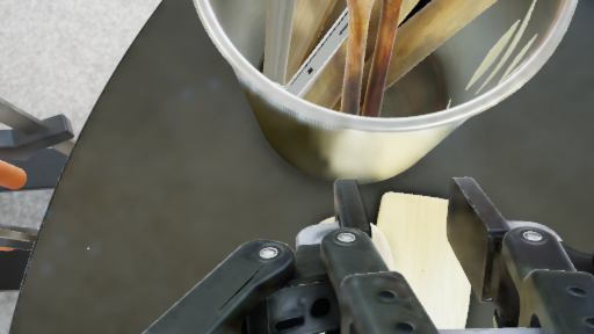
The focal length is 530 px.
What's the depth of the point at column 567, row 306 in this frame? approximately 0.089 m
How far does the camera sit from the wooden spoon @ column 389, row 20? approximately 0.212 m
Is it the point at column 163, row 298 or the point at column 218, row 27 that's farther from the camera? the point at column 163, row 298
